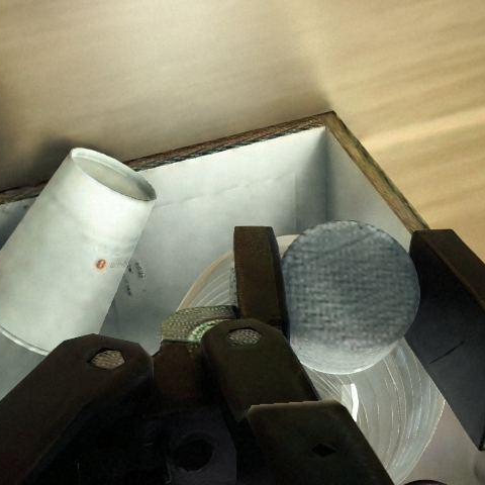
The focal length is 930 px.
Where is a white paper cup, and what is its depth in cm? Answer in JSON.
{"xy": [107, 219], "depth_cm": 53.6}
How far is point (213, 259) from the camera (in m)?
0.655
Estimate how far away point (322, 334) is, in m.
0.158
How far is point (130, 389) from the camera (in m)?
0.115
